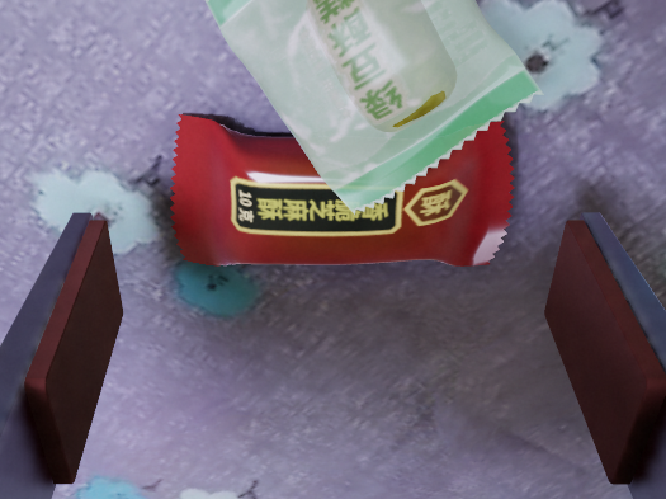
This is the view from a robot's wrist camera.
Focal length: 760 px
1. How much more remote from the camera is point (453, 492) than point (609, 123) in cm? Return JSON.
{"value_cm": 7}
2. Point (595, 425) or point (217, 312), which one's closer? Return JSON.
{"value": "point (595, 425)"}
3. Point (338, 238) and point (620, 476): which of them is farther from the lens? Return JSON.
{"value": "point (338, 238)"}
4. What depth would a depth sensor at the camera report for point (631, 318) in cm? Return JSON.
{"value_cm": 12}
